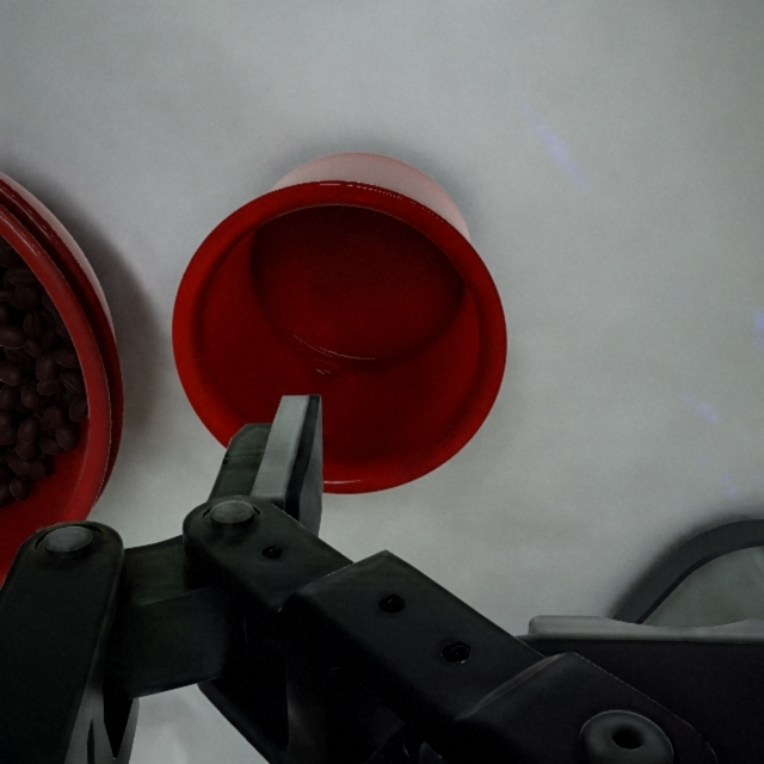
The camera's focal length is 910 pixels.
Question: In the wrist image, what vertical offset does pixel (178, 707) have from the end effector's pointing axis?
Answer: down by 22.8 cm

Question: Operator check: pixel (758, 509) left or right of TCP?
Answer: right

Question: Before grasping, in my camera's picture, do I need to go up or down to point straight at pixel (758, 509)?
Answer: down

